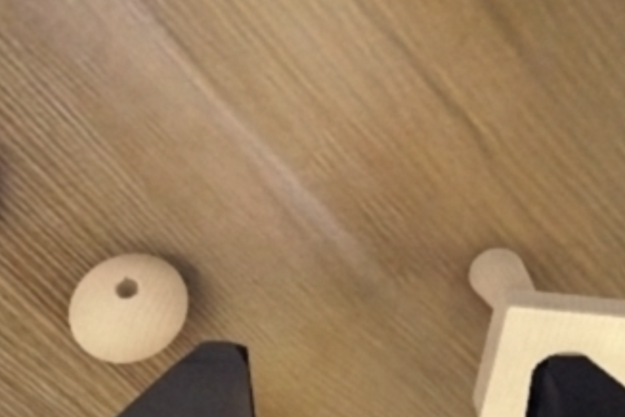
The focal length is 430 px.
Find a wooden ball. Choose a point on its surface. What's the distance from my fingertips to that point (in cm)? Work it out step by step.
Where the fingertips would meet: pixel (389, 400), depth ≈ 7.9 cm
Wooden ball: pixel (121, 287), depth ≈ 15.8 cm
Forward = object depth - fingertip depth = 15.8 - 7.9 = 7.9 cm
Right of the fingertips ≈ -9.2 cm
Down from the fingertips ≈ -0.2 cm
Straight-line distance = √(forward² + right² + down²) = √(7.9² + (-9.2)² + (-0.2)²) = 12.1 cm
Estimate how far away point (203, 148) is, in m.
0.173
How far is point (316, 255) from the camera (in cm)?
18.7
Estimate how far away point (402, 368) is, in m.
0.203
